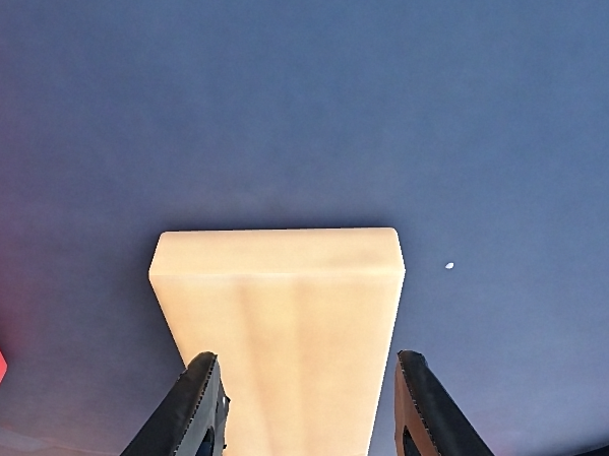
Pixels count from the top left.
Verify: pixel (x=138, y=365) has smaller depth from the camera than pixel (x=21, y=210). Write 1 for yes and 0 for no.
0
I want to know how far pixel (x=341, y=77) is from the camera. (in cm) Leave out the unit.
9.0
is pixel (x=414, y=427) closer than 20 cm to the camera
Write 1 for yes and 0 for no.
1
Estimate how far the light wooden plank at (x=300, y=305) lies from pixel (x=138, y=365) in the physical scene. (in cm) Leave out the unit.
9.0
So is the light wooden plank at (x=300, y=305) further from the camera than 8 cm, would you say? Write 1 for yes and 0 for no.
1
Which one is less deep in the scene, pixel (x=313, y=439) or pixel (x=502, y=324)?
pixel (x=502, y=324)
